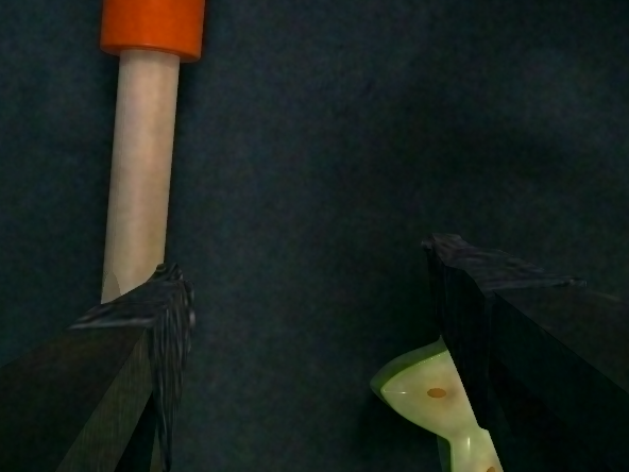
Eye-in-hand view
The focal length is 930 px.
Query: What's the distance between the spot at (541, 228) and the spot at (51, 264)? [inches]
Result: 4.2 in.
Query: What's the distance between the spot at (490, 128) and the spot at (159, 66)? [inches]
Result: 2.9 in.
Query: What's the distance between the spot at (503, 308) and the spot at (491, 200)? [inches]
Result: 3.5 in.
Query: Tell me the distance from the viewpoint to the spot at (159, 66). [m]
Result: 0.180 m.
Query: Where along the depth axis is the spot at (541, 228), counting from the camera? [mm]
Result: 207 mm.
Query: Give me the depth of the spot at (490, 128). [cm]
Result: 20.5 cm.
